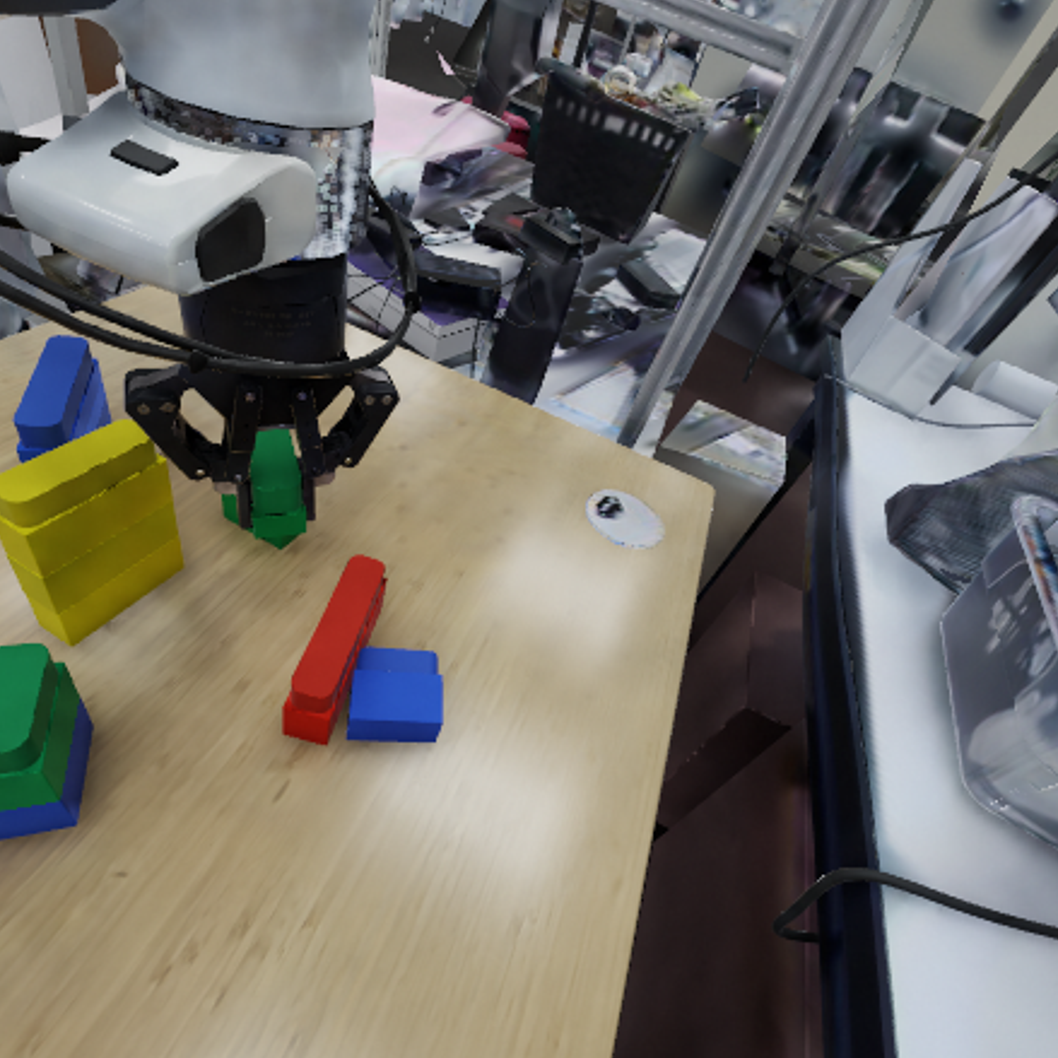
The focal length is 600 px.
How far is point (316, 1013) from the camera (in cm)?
31.6
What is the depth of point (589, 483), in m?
0.707
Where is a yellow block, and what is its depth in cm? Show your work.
Position in the image: (90, 485)
Opposite edges: (57, 448), (104, 542)
Apparent size = sqrt((104 - 57)**2 + (542 - 448)**2) = 105 px
Real size ~ 6.5 cm
Distance from the camera = focal length * real size / apparent size = 600 * 6.5 / 105 = 37.1 cm
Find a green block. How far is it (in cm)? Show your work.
Position in the image: (8, 767)
Opposite edges: (0, 811), (31, 643)
Apparent size = sqrt((31 - 0)**2 + (811 - 643)**2) = 171 px
Real size ~ 8.6 cm
Distance from the camera = focal length * real size / apparent size = 600 * 8.6 / 171 = 30.2 cm
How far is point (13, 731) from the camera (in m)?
0.284
